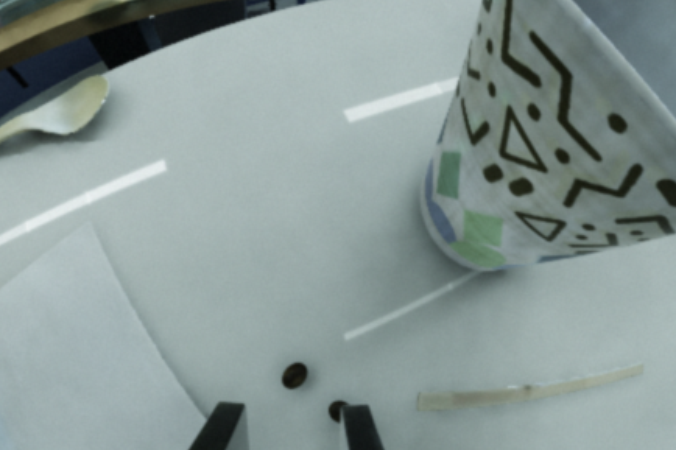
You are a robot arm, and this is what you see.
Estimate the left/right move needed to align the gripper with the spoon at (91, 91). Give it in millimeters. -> 118 millimeters left
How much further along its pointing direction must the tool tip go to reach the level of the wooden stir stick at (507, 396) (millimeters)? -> roughly 35 millimeters
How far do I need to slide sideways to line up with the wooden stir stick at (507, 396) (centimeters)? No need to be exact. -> 8 centimeters right
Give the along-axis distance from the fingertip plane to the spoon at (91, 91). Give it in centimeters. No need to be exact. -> roughly 7 centimeters
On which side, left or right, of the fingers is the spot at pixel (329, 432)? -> right
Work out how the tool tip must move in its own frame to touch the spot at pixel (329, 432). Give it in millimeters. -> 11 millimeters right / 21 millimeters down / 34 millimeters forward
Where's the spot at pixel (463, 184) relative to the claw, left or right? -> right
